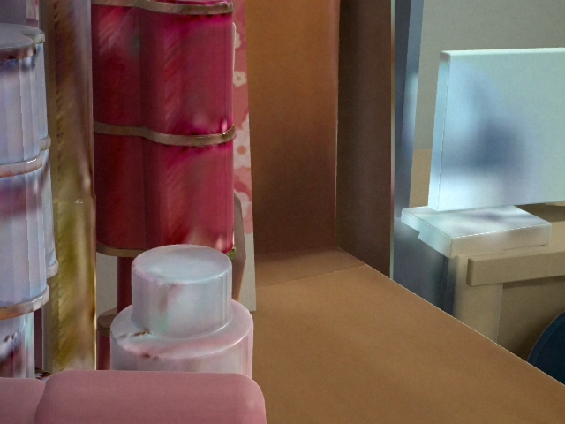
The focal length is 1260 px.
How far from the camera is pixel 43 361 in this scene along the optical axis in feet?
1.092

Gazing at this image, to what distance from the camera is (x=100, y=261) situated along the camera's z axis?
0.419 metres

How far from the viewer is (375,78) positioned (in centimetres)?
50.4

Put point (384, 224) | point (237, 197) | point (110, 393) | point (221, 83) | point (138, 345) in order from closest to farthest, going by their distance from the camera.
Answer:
1. point (110, 393)
2. point (138, 345)
3. point (221, 83)
4. point (237, 197)
5. point (384, 224)

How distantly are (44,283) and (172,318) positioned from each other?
0.097 feet

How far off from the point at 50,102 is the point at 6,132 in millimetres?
52

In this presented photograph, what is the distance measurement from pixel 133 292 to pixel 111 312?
93mm

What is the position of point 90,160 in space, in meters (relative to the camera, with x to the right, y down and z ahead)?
(-0.049, -0.013, 0.320)

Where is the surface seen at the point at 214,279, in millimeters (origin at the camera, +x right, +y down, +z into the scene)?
(-15, 15, 286)

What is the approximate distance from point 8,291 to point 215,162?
0.090 metres

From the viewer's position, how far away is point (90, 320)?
12.97 inches

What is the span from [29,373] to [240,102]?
148 millimetres

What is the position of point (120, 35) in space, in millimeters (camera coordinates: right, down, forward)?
(-44, -48, 339)

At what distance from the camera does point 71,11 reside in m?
0.309

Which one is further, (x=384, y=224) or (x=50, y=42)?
(x=384, y=224)

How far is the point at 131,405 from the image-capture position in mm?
257

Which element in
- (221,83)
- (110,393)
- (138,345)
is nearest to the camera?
(110,393)

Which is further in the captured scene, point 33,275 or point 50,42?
point 50,42

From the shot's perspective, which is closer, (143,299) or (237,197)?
(143,299)

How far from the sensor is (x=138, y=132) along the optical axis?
1.139 ft

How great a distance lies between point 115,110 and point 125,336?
0.081m

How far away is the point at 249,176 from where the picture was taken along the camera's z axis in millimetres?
433

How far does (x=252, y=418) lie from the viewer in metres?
0.259
